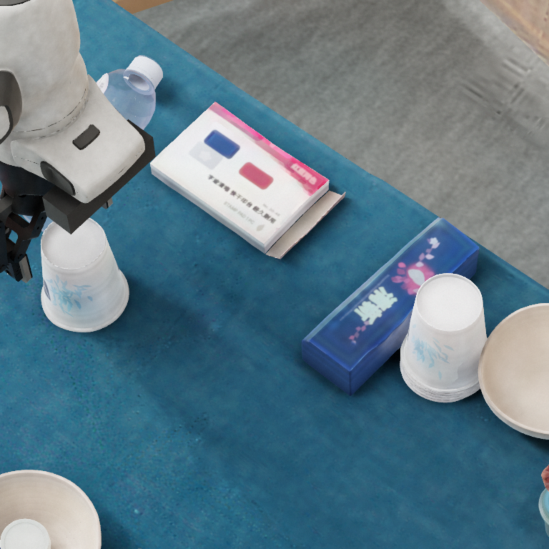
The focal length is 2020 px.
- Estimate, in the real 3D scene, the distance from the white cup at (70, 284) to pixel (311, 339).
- Approx. 0.20m
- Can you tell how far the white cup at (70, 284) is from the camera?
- Approx. 1.63m
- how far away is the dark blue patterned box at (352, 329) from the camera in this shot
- Approx. 1.63m
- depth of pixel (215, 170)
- Approx. 1.75m
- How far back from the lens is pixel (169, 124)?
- Approx. 1.79m
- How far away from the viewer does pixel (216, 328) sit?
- Approx. 1.68m
